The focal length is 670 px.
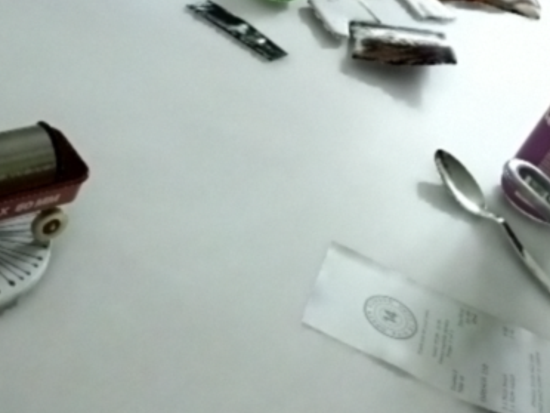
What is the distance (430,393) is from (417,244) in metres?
0.122

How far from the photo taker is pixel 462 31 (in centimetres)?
81.5

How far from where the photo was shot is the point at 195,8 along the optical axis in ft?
2.117

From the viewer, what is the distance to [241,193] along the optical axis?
0.464 meters

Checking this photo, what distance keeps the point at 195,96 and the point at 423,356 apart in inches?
10.30

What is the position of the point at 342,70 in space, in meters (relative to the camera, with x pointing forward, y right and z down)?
(0.649, 0.062, -0.129)

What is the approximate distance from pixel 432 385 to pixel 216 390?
12.7 cm

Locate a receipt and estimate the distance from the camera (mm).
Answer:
[414, 341], 414 mm

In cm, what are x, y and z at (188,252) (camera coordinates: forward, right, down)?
(40.5, -5.3, 2.8)

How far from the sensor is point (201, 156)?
480 millimetres

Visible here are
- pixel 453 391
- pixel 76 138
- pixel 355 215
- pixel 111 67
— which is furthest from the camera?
pixel 111 67

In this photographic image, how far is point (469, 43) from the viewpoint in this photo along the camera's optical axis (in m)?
0.793

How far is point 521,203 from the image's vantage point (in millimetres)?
549

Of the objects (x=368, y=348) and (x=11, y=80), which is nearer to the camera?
(x=368, y=348)

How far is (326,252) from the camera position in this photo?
447 millimetres

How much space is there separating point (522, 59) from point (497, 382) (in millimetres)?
499

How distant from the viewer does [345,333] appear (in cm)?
39.9

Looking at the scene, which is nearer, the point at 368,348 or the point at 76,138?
the point at 368,348

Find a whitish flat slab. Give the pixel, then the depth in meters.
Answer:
(333,6), 0.733 meters
